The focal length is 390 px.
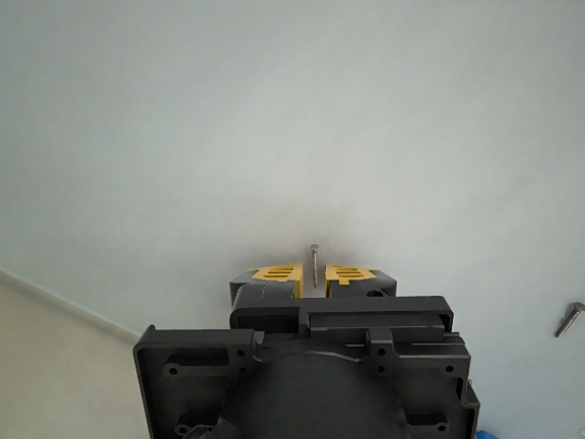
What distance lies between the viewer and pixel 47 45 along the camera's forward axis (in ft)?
0.52

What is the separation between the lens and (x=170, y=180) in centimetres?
18.7

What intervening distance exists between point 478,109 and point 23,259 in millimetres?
238

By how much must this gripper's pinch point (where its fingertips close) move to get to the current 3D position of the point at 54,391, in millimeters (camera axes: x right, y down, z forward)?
(-137, 59, 2)

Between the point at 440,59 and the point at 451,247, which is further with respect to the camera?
the point at 451,247

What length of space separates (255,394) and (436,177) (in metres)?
0.12

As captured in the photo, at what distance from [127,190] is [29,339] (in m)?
0.11

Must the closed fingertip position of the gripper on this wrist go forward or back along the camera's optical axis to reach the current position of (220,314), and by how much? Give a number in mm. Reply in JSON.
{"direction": "forward", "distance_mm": 21}

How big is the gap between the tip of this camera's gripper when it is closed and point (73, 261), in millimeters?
129

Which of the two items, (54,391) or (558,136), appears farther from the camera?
(54,391)

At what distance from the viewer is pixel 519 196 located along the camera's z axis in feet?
0.59

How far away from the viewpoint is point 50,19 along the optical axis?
0.15m

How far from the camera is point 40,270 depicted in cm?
22.3

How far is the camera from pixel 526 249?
0.20 meters

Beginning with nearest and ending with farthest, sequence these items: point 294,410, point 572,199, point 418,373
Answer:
point 294,410, point 418,373, point 572,199

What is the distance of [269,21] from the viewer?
14.7cm

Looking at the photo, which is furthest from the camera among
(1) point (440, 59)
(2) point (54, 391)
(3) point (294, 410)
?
(2) point (54, 391)

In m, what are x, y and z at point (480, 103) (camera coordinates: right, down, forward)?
(0.078, -0.048, 0.158)

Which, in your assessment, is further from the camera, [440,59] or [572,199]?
[572,199]

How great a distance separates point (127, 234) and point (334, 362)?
0.14m

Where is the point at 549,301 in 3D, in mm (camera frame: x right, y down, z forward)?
(148, 47, 217)

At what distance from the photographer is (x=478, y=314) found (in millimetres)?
226

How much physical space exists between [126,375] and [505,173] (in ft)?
0.79

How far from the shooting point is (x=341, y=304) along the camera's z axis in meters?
0.12

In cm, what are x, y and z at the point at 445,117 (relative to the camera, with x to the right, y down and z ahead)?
(6.5, -4.3, 16.3)

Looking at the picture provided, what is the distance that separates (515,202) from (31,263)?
251 millimetres

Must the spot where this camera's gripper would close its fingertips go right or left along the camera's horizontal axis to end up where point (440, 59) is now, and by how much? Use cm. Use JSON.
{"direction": "right", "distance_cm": 4.6}
